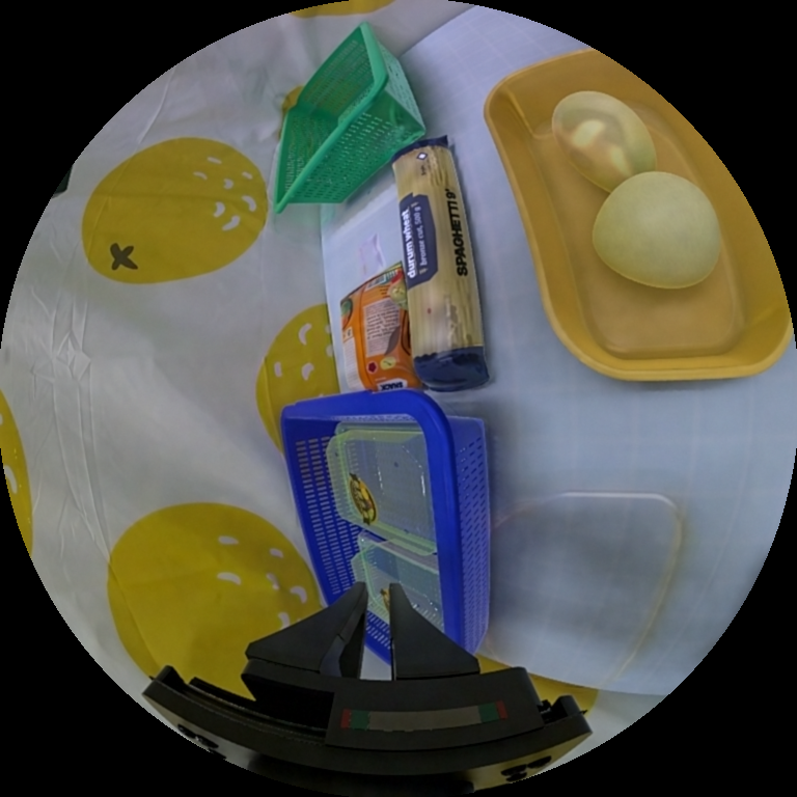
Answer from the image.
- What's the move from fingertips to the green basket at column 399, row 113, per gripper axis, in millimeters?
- Right 10 millimeters, then up 406 millimeters, then forward 81 millimeters.
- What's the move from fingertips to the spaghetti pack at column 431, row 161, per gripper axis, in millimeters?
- Right 42 millimeters, then up 325 millimeters, then forward 91 millimeters.
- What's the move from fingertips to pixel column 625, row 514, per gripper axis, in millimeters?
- Right 186 millimeters, then up 5 millimeters, then forward 37 millimeters.
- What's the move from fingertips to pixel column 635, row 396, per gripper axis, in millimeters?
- Right 177 millimeters, then up 97 millimeters, then forward 33 millimeters.
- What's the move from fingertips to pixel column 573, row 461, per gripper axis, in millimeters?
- Right 148 millimeters, then up 45 millimeters, then forward 72 millimeters.
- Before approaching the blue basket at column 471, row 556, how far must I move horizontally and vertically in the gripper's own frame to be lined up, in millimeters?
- Right 72 millimeters, then down 39 millimeters.
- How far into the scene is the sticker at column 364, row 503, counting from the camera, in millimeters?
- 271 millimeters.
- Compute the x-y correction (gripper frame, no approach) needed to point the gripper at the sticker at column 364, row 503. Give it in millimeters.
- Left 25 millimeters, then down 16 millimeters.
